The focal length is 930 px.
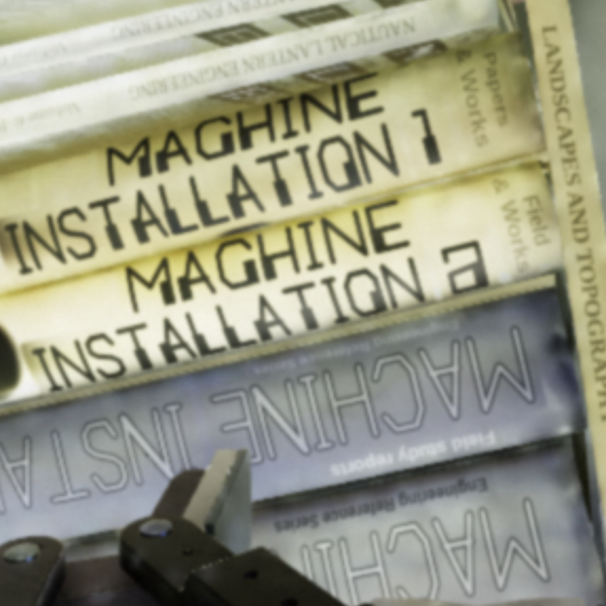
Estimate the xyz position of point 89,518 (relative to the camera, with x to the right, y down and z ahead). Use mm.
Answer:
(-53, 53, 252)

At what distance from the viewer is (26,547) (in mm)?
153

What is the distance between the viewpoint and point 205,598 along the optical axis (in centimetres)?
13.2

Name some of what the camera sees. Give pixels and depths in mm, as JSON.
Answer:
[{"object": "thin book", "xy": [554, 98], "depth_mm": 176}, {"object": "cream volume", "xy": [172, 300], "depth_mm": 237}]

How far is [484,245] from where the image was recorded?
21.7 centimetres

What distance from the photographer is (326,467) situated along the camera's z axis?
23.3cm

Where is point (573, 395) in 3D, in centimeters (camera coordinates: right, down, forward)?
(6.4, 2.2, 21.6)

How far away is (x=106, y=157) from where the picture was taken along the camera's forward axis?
0.779 ft

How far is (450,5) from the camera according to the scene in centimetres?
20.0

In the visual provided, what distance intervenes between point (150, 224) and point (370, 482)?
8.4 cm

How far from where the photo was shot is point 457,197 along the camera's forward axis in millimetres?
216

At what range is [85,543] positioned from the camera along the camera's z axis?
10.14 inches

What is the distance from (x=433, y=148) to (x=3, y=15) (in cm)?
11.4
